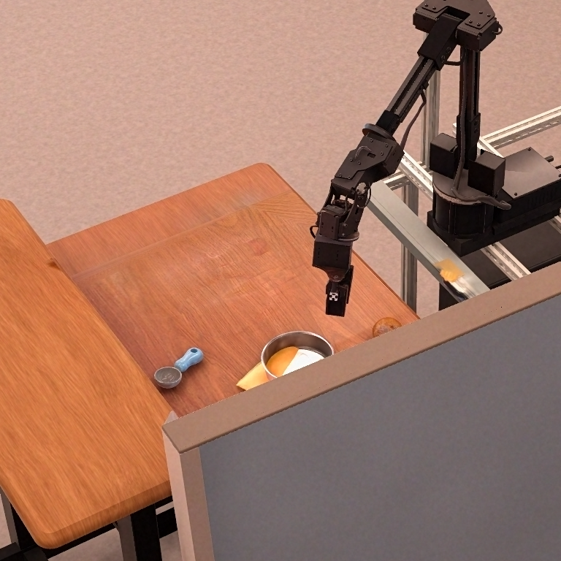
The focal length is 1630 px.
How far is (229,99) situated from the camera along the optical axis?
12.427ft

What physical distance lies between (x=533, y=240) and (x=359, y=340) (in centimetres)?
53.7

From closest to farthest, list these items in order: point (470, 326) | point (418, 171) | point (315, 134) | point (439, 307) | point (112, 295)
point (470, 326) → point (112, 295) → point (418, 171) → point (439, 307) → point (315, 134)

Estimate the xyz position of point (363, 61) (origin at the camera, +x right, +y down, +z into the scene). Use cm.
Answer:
(19.7, -52.1, 388.6)

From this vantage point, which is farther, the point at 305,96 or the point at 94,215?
the point at 305,96

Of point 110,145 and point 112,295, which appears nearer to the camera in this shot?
point 112,295

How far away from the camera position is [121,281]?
92.51 inches

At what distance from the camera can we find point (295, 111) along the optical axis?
3.74 meters

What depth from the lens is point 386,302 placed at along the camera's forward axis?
229.4cm

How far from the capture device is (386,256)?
3.34 m

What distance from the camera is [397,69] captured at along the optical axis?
385.8cm

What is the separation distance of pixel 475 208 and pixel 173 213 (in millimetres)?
465

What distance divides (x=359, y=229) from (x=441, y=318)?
1.49 meters

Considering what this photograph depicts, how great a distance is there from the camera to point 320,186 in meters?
3.53

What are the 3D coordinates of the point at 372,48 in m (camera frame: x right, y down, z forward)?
(0.221, -0.558, 3.928)

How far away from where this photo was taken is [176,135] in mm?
3689

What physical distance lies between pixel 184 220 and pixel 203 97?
139.1cm

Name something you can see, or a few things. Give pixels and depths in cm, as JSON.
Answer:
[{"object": "scoop", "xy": [166, 378], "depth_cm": 219.1}]
